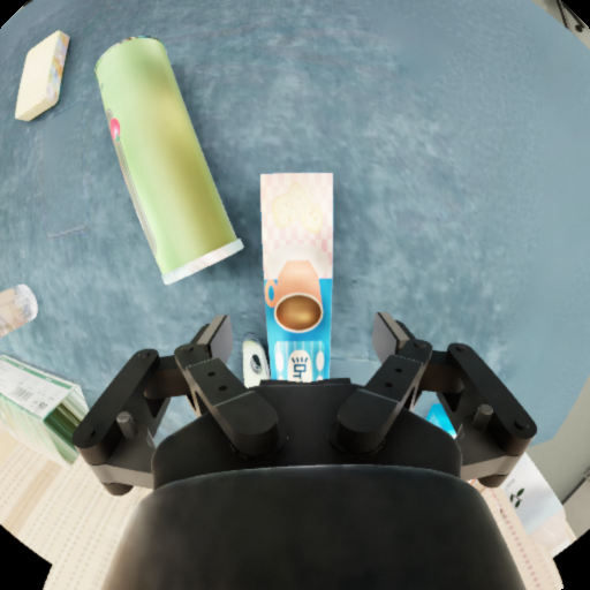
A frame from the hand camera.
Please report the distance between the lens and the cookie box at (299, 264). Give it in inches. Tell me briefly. About 7.9 in.
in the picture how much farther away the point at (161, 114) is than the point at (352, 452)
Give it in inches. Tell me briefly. Around 3.7 in deeper.
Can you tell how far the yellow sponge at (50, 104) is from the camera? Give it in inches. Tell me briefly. Maybe 6.9 in.
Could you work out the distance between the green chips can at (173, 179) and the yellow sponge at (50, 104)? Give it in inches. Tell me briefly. approx 10.1 in
